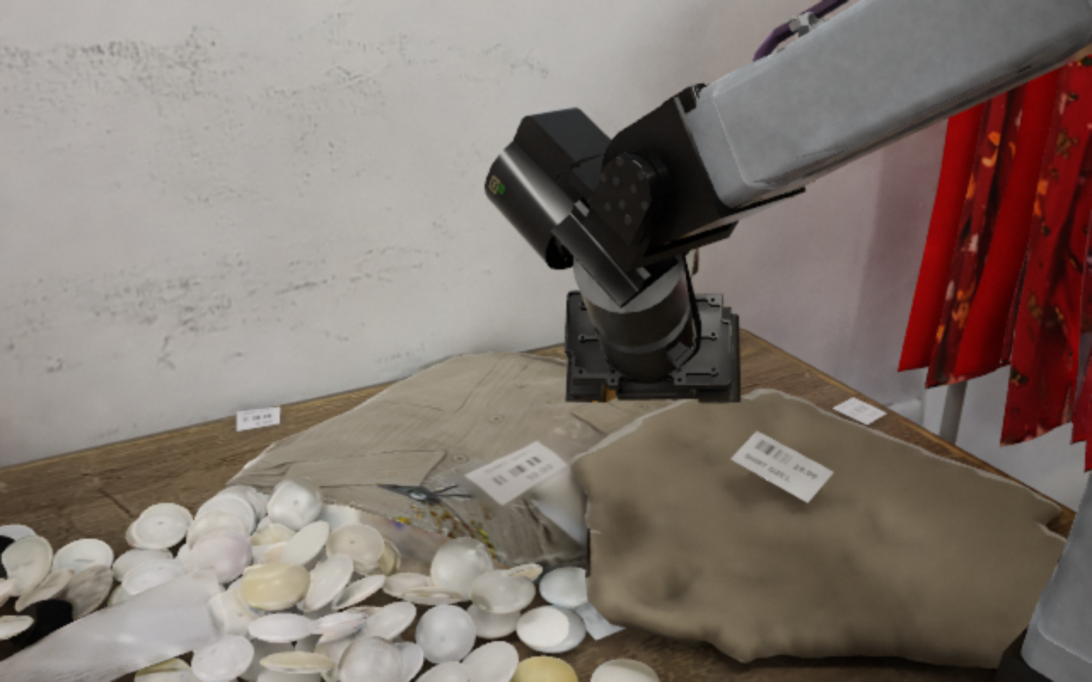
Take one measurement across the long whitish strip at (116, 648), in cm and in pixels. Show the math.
Physical size ≈ 4.0 cm
Opposite edges: (101, 608), (125, 673)
Size in pixels = √((125 - 101)² + (673 - 608)²) = 69 px
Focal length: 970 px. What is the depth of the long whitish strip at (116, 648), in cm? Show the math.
Distance from the camera = focal length · physical size / size in pixels = 970 · 4.0 / 69 = 56.2 cm
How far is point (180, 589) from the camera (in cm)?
61.2
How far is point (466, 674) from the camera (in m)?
0.567
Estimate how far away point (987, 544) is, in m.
0.679
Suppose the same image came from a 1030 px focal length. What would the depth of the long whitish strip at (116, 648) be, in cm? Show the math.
Distance from the camera = focal length · physical size / size in pixels = 1030 · 4.0 / 69 = 59.7 cm
